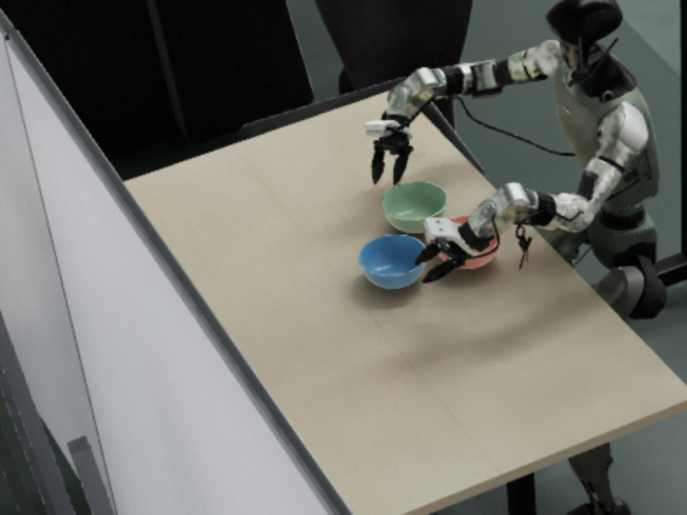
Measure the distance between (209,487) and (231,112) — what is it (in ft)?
10.033

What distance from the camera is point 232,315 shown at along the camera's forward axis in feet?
14.239

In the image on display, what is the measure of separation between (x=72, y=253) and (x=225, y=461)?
69.1 cm

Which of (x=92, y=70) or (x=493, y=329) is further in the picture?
(x=92, y=70)

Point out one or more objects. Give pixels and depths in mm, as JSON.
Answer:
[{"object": "blue bowl", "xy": [385, 266], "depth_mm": 4403}, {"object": "green bowl", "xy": [412, 208], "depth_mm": 4543}]

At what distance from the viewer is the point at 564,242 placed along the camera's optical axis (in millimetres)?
4665

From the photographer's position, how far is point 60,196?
138.30 inches

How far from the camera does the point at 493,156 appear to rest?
6.013m

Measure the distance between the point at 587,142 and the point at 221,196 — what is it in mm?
800

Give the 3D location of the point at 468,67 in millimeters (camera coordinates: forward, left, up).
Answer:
(4549, -253, 384)

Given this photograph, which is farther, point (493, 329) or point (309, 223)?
point (309, 223)

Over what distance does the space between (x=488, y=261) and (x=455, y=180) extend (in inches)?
12.27

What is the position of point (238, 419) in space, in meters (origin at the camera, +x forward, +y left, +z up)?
(2.862, 0.134, -0.207)

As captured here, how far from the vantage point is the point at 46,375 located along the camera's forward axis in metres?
4.319

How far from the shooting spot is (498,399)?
4.073m

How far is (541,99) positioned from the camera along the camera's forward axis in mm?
6207

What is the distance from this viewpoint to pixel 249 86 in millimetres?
6143

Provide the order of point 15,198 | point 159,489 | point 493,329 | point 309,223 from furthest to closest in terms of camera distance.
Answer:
point 309,223 → point 493,329 → point 15,198 → point 159,489
